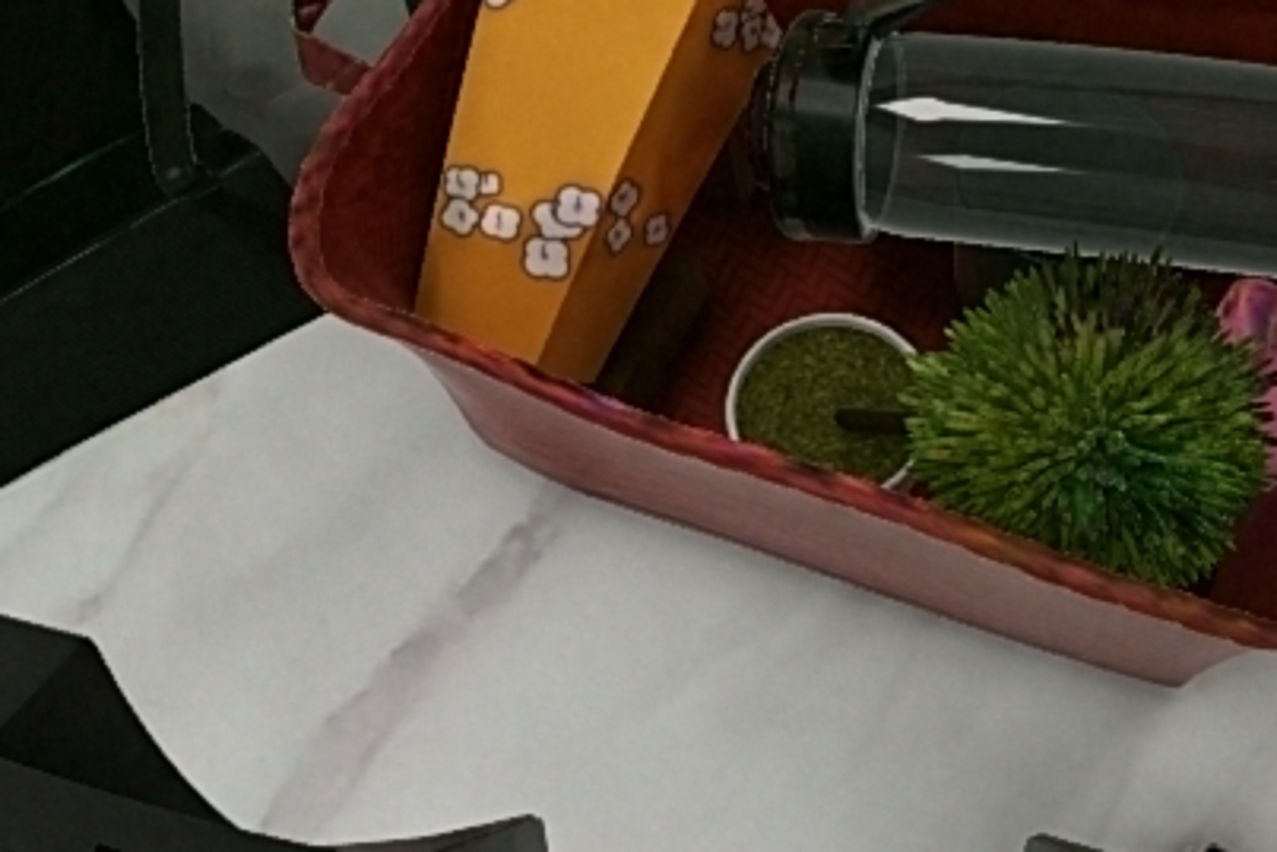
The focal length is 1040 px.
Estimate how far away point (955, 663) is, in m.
0.393
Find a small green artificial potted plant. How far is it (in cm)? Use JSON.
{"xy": [1072, 460], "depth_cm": 25.7}
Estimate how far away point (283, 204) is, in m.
0.933
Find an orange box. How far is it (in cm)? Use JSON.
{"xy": [552, 254], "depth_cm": 37.2}
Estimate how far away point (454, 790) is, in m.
0.380
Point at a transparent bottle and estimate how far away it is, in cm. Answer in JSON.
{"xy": [1186, 185], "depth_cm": 31.4}
